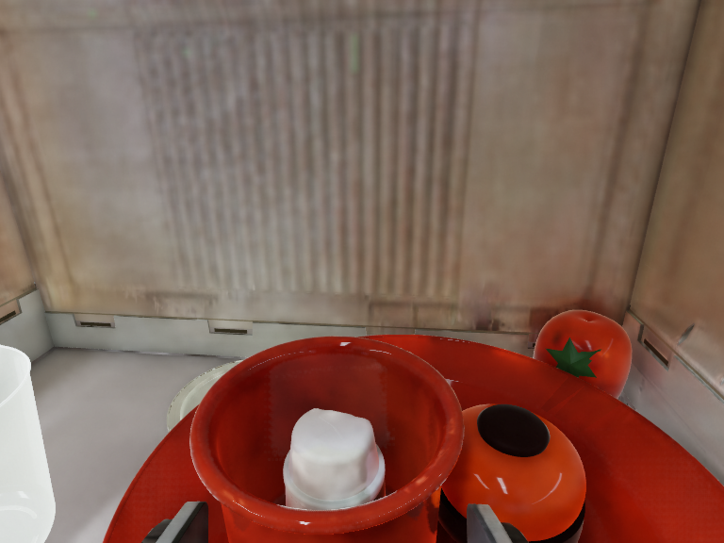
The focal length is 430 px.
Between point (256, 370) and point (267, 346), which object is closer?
point (256, 370)

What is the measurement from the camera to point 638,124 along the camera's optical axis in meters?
0.262

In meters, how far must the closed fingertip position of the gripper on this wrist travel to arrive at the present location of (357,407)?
0.049

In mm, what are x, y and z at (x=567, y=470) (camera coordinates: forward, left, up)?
(177, -82, -80)

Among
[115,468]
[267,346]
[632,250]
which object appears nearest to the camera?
[115,468]

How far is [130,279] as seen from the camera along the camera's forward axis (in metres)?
0.338

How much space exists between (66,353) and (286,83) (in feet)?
0.928

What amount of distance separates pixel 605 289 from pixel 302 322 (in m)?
0.214

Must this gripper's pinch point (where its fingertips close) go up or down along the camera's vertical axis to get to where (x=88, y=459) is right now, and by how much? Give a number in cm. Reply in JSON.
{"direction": "down", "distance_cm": 2.2}

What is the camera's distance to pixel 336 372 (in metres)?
0.192

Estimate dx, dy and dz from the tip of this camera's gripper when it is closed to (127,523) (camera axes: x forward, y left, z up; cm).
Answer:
(1.8, 8.7, -1.6)

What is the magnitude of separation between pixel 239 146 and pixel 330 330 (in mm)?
147

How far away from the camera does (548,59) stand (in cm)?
25.9

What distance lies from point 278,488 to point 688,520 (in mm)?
173

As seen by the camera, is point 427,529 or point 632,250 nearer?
point 427,529

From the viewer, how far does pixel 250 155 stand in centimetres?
29.2

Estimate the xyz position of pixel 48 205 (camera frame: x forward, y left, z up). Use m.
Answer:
(0.320, 0.238, 0.050)

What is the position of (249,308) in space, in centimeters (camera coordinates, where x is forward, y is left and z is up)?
(33.3, 8.8, -2.9)

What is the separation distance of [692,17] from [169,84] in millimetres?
307

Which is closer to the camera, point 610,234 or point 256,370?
point 256,370

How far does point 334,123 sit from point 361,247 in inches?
3.40

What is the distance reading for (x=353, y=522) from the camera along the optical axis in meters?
0.110

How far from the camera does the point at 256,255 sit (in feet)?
1.048

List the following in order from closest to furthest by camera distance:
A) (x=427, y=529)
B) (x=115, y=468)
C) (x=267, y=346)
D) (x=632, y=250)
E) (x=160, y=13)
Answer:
(x=427, y=529) < (x=115, y=468) < (x=160, y=13) < (x=632, y=250) < (x=267, y=346)

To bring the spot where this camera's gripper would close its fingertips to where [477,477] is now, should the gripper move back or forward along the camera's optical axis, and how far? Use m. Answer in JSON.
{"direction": "forward", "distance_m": 0.020}

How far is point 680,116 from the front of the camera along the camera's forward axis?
25.3 centimetres

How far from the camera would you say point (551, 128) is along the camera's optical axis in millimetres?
272
